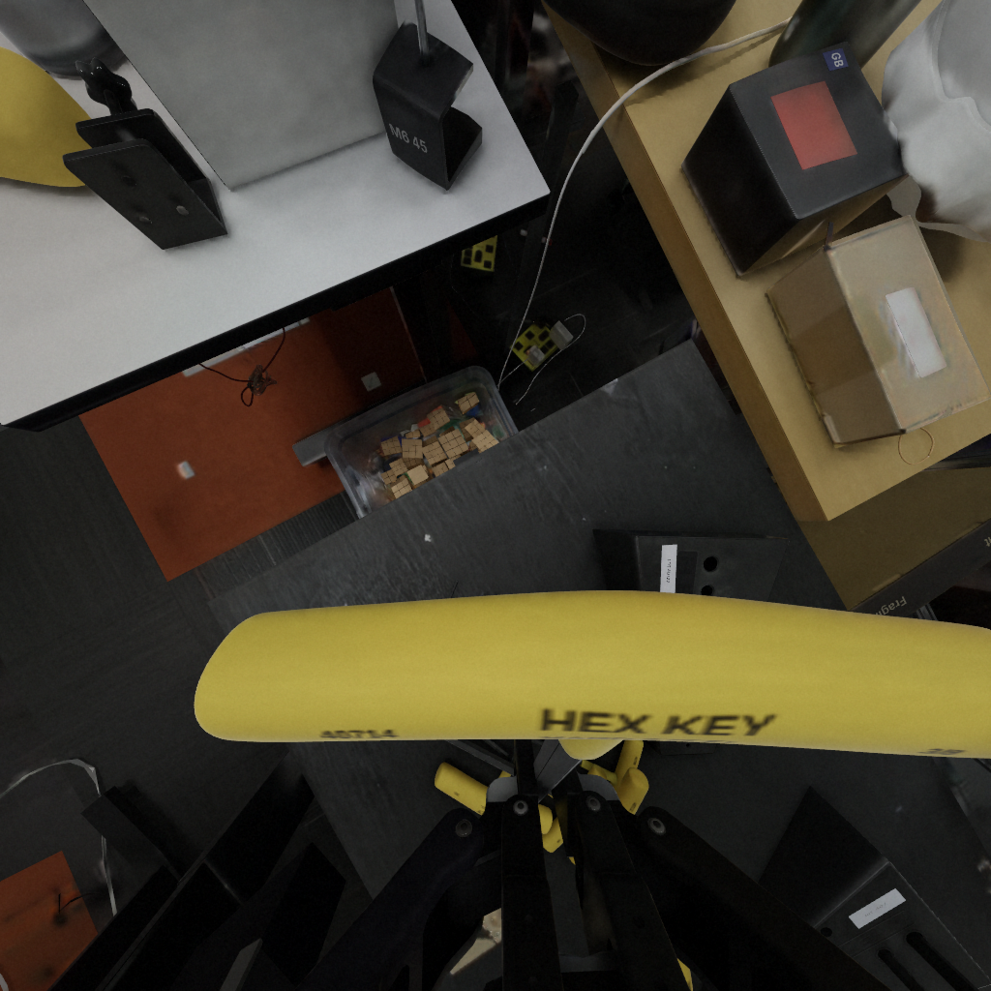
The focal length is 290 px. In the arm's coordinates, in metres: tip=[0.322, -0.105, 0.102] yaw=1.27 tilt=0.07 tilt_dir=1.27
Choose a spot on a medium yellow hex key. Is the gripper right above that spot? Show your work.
Medium yellow hex key: pixel (466, 792)
Spot straight below the gripper: (506, 634)
Error right in the image: about -0.034 m
Error up in the image: about -0.116 m
Image right, in the arm's axes = (cos(yaw), sin(yaw)) = (cos(1.27), sin(1.27)) = (0.296, 0.955)
Image up, in the arm's axes = (-sin(yaw), cos(yaw)) = (-0.955, 0.296)
Move = error right * image right + error up * image up = -0.034 * (0.296, 0.955) + (-0.116) * (-0.955, 0.296) = (0.101, -0.067) m
Target = tip + move = (0.322, -0.105) + (0.101, -0.067) = (0.423, -0.172) m
Length of the move = sqrt(0.101^2 + (-0.067)^2) = 0.121 m
Lined up (within 0.02 m)? 0.121 >= 0.02, so no
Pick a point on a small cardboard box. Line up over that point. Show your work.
Small cardboard box: pixel (857, 368)
Spot straight below the gripper: (506, 634)
Error right in the image: about 0.273 m
Error up in the image: about 0.223 m
Image right, in the arm's axes = (cos(yaw), sin(yaw)) = (cos(1.27), sin(1.27)) = (0.296, 0.955)
Image up, in the arm's axes = (-sin(yaw), cos(yaw)) = (-0.955, 0.296)
Move = error right * image right + error up * image up = 0.273 * (0.296, 0.955) + 0.223 * (-0.955, 0.296) = (-0.132, 0.327) m
Target = tip + move = (0.322, -0.105) + (-0.132, 0.327) = (0.190, 0.222) m
Length of the move = sqrt((-0.132)^2 + 0.327^2) = 0.353 m
Lined up already (within 0.02 m)? 0.353 >= 0.02, so no
